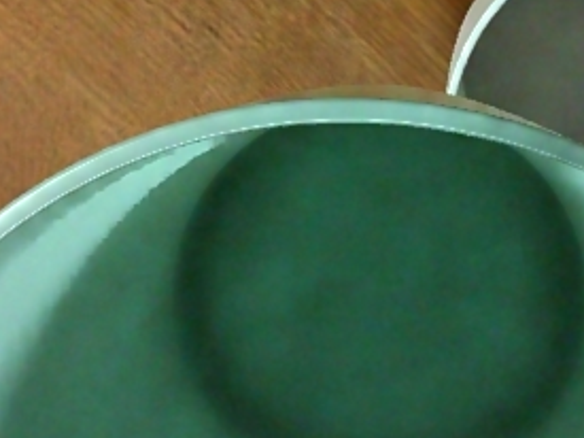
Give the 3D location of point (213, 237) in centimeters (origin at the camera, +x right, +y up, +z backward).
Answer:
(-1.0, -0.2, -16.6)

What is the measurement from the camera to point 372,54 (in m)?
0.310

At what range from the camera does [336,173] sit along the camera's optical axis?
0.163 metres

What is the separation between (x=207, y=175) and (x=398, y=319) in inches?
1.30

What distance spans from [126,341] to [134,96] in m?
0.173

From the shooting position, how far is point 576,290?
0.533 ft

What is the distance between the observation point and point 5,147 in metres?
0.320

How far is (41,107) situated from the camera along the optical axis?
31.7 cm

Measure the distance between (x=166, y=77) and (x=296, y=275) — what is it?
0.156m

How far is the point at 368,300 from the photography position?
0.167m

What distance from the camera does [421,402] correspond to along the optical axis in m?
0.169

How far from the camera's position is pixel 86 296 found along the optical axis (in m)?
0.131

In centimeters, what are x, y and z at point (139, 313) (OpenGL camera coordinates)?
(-1.8, -1.1, -15.3)

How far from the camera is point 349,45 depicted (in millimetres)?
310

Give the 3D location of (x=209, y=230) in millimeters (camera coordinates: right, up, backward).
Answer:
(-11, -2, -166)
